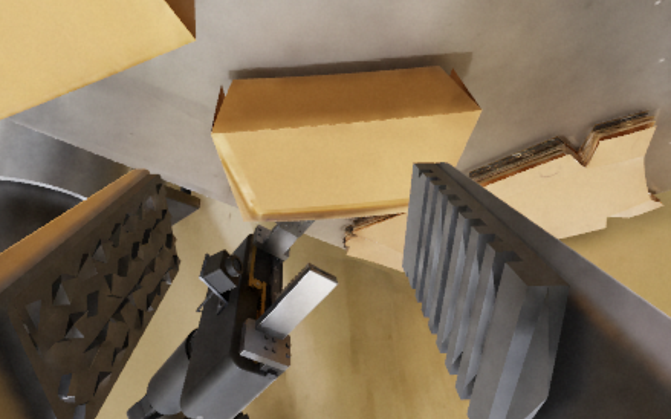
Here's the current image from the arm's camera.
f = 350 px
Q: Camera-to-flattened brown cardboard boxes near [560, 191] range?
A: 35.1 cm
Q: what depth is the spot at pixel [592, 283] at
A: 3.5 cm
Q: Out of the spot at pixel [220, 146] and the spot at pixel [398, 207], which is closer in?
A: the spot at pixel [220, 146]
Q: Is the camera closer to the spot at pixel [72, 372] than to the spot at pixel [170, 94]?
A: yes
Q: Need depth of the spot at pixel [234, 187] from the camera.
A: 21.3 cm
